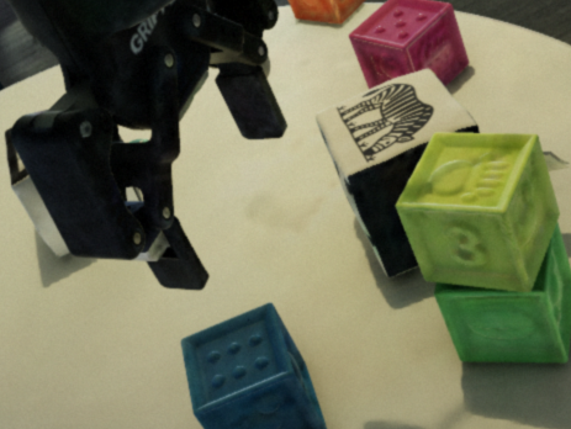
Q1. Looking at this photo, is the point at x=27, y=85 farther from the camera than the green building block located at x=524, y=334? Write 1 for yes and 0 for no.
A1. 1

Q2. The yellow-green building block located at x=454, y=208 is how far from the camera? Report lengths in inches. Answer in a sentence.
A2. The yellow-green building block located at x=454, y=208 sits about 17.8 in away.

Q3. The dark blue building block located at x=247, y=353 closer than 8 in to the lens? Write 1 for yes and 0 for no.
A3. 0

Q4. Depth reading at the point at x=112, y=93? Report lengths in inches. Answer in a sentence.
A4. The depth is 13.4 in.

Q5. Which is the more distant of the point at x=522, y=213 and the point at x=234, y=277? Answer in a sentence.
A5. That's the point at x=234, y=277.

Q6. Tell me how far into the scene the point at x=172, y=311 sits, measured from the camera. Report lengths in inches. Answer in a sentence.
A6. That's 25.2 in.

